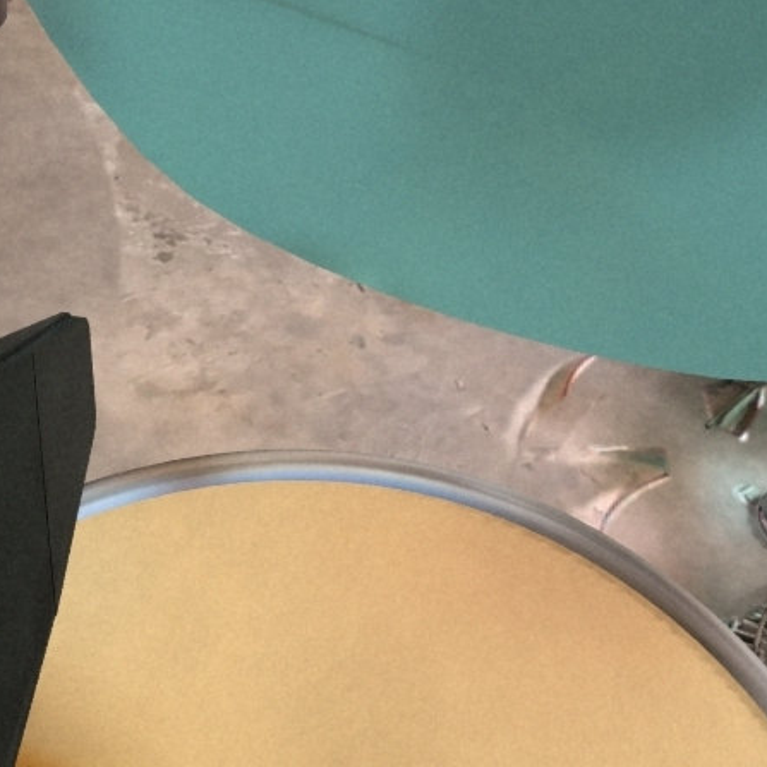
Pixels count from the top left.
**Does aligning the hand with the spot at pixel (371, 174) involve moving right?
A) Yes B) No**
B) No

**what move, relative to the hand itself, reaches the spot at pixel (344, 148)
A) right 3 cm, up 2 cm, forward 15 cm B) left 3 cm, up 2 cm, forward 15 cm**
B) left 3 cm, up 2 cm, forward 15 cm

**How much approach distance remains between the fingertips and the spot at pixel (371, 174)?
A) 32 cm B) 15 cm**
B) 15 cm

